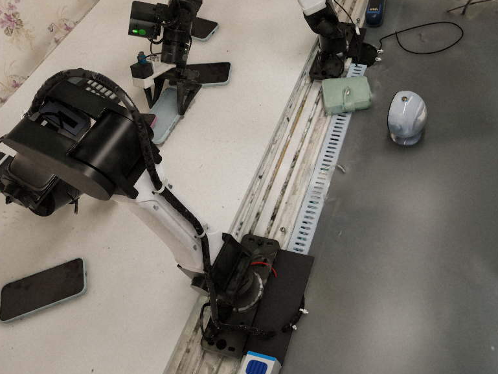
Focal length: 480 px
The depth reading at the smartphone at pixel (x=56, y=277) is 850 mm.
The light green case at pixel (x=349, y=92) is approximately 101 mm in width.
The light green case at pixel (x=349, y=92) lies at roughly 1026 mm from the camera.
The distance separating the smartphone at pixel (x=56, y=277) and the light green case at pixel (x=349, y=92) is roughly 663 mm.
